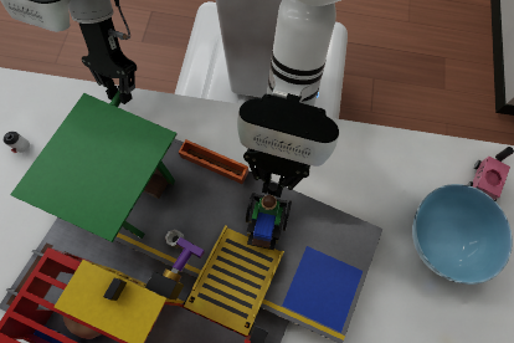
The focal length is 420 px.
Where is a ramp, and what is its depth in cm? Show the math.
Location: (241, 270)
Edges: (203, 266), (265, 293)
Apparent size = √((265 - 203)² + (293 - 266)²) = 68 px
Real size ≈ 9.5 cm
Depth = focal length × real size / apparent size = 420 × 9.5 / 68 = 58.7 cm
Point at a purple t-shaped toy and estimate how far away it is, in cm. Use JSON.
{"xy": [186, 251], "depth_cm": 54.0}
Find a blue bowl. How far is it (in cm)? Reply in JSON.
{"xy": [453, 218], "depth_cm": 71.3}
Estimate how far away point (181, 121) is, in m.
0.747
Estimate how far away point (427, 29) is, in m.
1.786
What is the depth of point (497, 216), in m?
0.667
